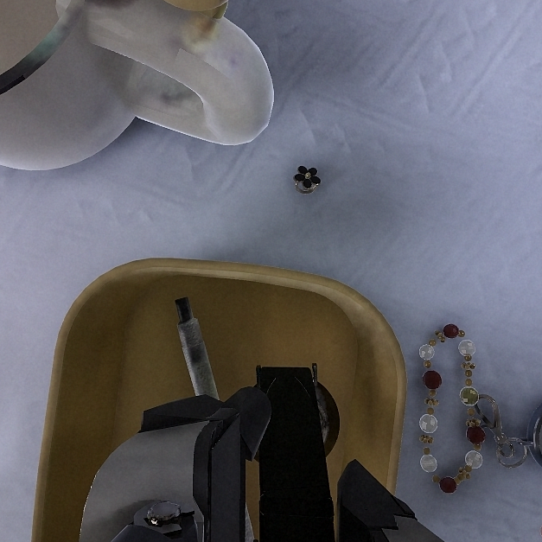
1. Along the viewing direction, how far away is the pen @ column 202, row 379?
20.4 centimeters
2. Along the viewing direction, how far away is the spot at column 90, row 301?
16.6 centimeters
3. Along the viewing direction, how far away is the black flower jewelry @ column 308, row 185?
20.4 centimeters
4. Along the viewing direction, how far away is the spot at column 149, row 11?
12.2 centimeters
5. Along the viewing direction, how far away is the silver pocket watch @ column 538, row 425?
21.4 centimeters
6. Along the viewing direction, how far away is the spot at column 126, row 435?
21.6 centimeters
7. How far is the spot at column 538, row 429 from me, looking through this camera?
21.4 centimeters
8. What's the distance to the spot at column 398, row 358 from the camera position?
16.1 centimeters
